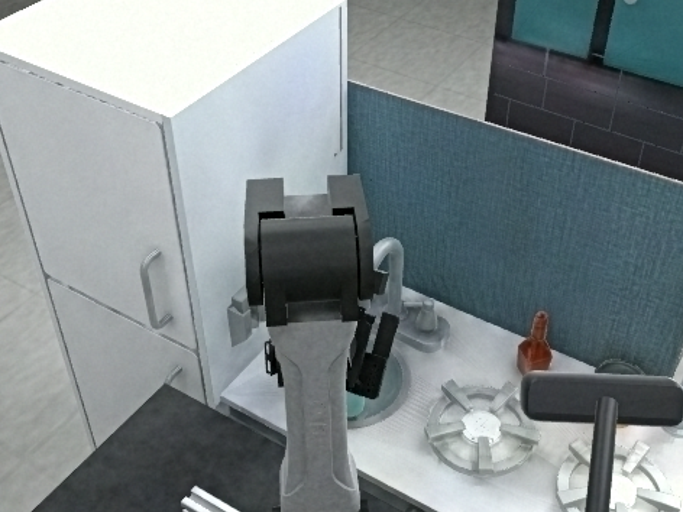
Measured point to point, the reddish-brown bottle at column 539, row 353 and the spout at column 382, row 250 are 233 mm apart.
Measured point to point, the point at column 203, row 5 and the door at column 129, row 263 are 306 mm apart.
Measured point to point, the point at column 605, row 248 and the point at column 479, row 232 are 165 mm apart.
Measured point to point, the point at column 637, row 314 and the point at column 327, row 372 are 532 mm apart.
